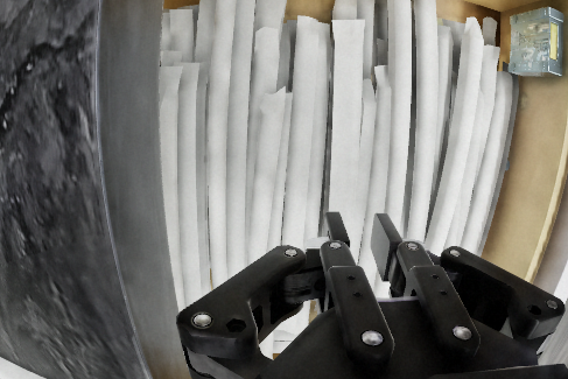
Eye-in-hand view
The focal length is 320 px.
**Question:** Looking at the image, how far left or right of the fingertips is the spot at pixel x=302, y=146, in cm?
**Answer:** Close to 2.9 cm to the left.

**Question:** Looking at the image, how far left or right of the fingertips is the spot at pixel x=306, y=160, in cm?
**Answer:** Close to 2.7 cm to the left.

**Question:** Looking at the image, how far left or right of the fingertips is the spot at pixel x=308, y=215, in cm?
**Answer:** Close to 2.5 cm to the left.

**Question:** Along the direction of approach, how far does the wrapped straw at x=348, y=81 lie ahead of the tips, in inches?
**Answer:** 1.1 in along the approach axis.

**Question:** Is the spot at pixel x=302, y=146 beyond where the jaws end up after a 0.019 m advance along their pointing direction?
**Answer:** Yes.

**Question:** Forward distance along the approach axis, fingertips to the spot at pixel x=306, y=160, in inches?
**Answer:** Roughly 1.5 in.

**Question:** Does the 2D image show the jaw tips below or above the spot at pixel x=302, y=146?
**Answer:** The jaw tips appear below the spot at pixel x=302, y=146 in the 2D image.

